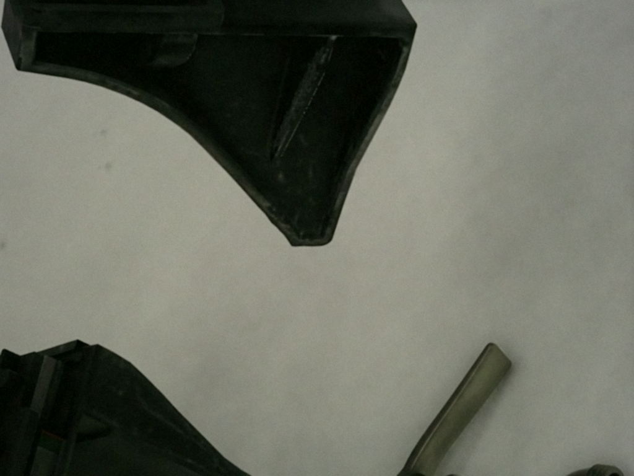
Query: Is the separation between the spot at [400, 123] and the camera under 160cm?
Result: Yes.
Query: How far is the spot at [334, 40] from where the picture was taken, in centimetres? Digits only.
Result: 51.7
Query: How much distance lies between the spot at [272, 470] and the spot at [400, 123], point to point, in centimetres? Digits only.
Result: 14.1
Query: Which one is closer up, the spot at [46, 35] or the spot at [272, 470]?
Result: spot at [46, 35]
